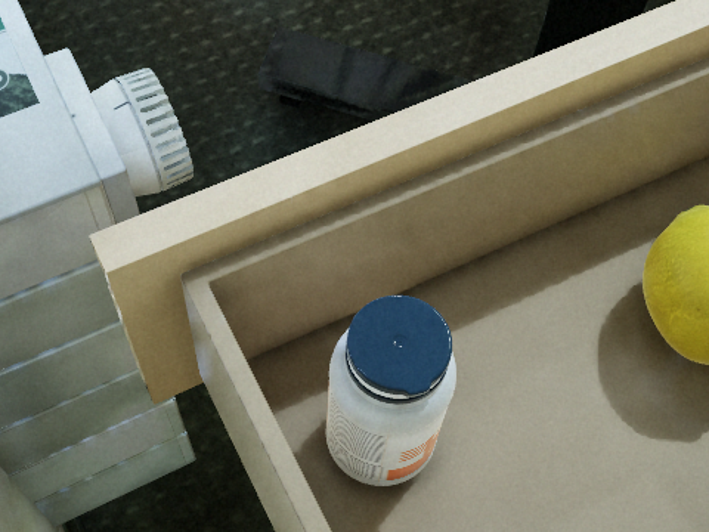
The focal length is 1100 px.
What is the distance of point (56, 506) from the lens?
820 millimetres

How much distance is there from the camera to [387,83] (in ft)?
3.87

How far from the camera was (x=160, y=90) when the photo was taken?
1.753ft

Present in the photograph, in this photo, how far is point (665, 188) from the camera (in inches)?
22.45

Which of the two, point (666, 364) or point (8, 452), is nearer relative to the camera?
point (666, 364)

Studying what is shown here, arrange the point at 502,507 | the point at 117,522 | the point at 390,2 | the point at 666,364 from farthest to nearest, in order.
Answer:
the point at 390,2
the point at 117,522
the point at 666,364
the point at 502,507

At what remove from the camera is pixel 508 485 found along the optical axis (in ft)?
1.61

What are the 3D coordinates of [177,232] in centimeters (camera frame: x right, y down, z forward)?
(-6.7, -1.3, 41.7)

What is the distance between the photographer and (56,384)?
650 mm

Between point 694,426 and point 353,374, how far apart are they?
191mm

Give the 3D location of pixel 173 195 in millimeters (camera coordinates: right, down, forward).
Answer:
(-193, -75, 1179)

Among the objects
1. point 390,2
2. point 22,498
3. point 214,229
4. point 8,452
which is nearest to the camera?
point 214,229

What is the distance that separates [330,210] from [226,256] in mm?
47

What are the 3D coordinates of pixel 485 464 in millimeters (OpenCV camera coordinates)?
(59, 90, 496)

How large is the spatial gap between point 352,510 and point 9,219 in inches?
7.77

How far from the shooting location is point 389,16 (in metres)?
1.30

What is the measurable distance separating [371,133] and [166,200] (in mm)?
763

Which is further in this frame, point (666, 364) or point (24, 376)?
point (24, 376)

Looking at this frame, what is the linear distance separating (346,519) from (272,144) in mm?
777

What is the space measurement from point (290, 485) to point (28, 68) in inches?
9.82

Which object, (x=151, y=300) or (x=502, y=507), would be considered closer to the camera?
(x=151, y=300)

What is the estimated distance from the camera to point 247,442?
0.45 meters

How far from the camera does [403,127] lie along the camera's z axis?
44.4 centimetres
